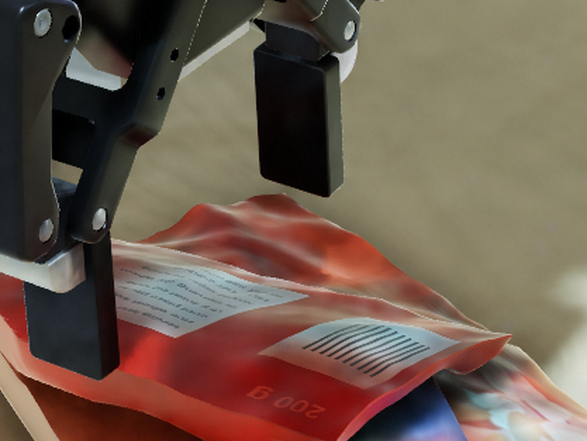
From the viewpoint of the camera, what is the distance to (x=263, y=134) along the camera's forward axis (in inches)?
28.05

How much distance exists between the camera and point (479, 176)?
2.562 ft

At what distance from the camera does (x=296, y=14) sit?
0.67 metres

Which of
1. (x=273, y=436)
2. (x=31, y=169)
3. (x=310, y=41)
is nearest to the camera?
(x=31, y=169)

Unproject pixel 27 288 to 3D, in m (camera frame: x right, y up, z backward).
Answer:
(-0.060, -0.015, -0.645)

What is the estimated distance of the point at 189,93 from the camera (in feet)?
2.71

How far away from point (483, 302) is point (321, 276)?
0.04m

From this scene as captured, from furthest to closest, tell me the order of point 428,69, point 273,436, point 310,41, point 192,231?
1. point 428,69
2. point 192,231
3. point 310,41
4. point 273,436

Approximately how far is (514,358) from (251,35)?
18.1 cm

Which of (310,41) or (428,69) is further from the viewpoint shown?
(428,69)

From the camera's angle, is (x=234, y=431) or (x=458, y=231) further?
(x=458, y=231)

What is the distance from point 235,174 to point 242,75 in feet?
0.15

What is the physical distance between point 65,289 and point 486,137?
0.20 m

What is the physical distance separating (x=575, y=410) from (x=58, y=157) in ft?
0.47

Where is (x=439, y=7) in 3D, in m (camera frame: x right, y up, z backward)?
(0.043, 0.063, -0.843)

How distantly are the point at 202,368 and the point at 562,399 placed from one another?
94mm

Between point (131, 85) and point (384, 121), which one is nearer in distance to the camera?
point (131, 85)

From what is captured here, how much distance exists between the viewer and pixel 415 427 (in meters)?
0.66

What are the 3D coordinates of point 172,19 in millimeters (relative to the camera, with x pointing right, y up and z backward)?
(-26, 43, -617)

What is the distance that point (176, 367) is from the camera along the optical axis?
65.7cm

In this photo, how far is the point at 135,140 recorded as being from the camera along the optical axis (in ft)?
2.04

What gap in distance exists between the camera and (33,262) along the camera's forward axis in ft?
2.04

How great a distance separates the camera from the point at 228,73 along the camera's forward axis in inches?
32.77
